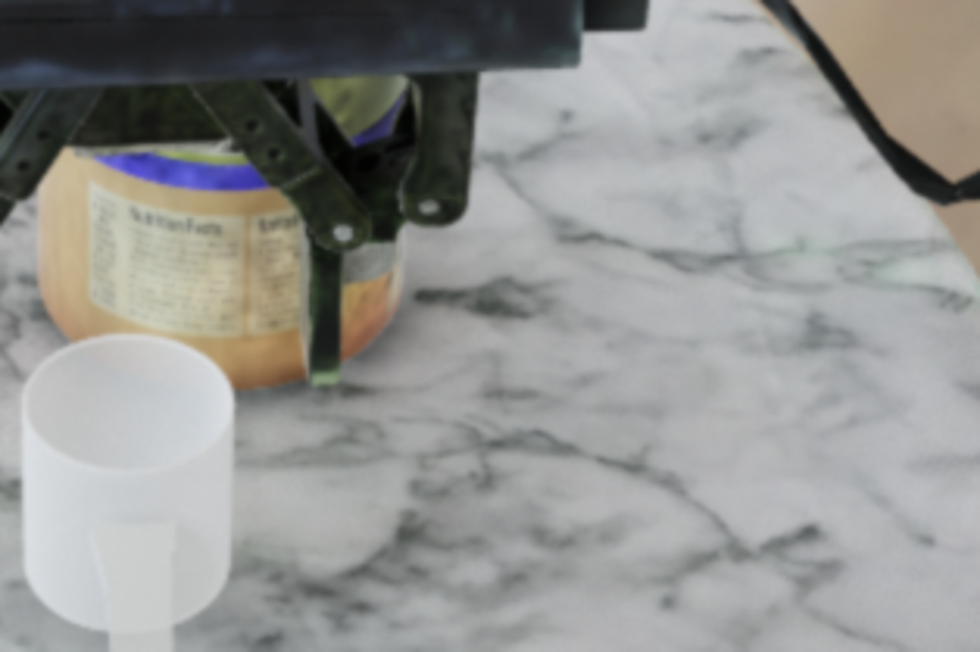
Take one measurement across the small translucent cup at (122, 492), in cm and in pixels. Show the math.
True size ≈ 4.5 cm
Edge pixels: (21, 492), (230, 492)
Size in the image = 230 − 21 = 209 px
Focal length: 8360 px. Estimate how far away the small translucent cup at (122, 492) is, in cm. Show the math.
Distance from the camera = focal length × true size ÷ size in the image = 8360 × 4.5 ÷ 209 = 180.0 cm
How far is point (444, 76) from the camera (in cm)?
174.1
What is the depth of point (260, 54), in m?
1.623
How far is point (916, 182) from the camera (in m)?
1.629
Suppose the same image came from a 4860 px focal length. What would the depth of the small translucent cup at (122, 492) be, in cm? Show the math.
Distance from the camera = focal length × true size ÷ size in the image = 4860 × 4.5 ÷ 209 = 104.6 cm
